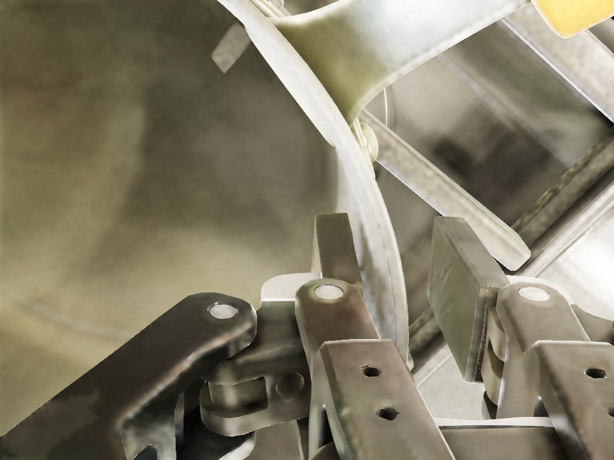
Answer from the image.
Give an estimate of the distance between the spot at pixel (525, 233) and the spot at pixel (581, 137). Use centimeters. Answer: ~4.5 cm
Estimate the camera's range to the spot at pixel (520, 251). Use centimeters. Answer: It's 25.0 cm away.
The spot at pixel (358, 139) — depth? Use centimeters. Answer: It's about 14.0 cm away.
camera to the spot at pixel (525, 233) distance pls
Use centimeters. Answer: Roughly 26.2 cm.
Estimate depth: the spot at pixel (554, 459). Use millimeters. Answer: I'd estimate 91 mm.
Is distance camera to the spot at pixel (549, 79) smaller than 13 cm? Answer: no
